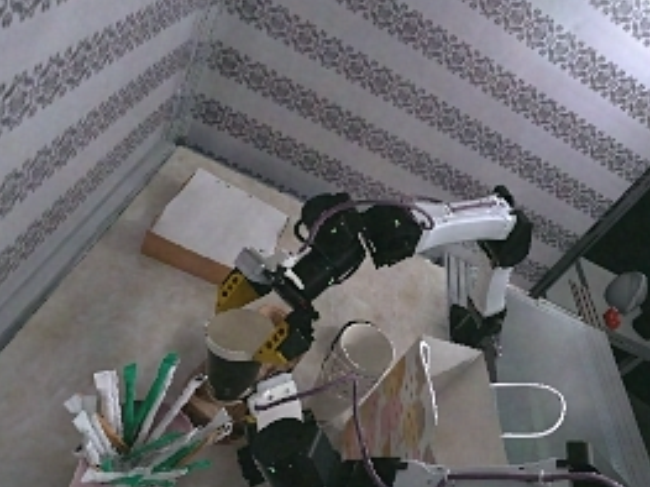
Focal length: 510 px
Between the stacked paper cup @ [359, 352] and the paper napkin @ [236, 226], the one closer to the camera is the stacked paper cup.
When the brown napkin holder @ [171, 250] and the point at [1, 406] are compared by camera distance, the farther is the brown napkin holder @ [171, 250].
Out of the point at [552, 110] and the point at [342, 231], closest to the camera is the point at [342, 231].
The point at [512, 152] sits 46 inches from the camera.
